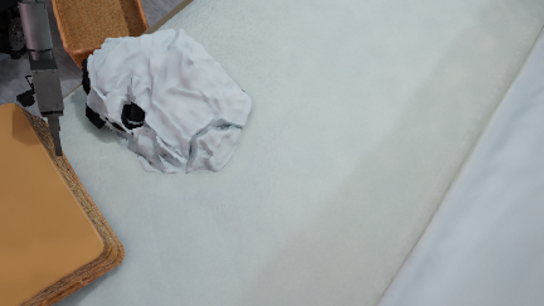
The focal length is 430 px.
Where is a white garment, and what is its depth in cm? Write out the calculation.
Location: (212, 146)
Opposite edges: (190, 145), (234, 153)
Size in pixels = sqrt((234 - 190)^2 + (153 - 145)^2) = 45 px
True size ≈ 10.5 cm
Depth = focal length * true size / size in pixels = 430 * 10.5 / 45 = 100.3 cm
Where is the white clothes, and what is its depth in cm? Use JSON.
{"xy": [166, 61], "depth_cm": 97.1}
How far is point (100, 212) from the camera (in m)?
0.93
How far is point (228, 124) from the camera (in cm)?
105.7
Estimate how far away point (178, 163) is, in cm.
100.8
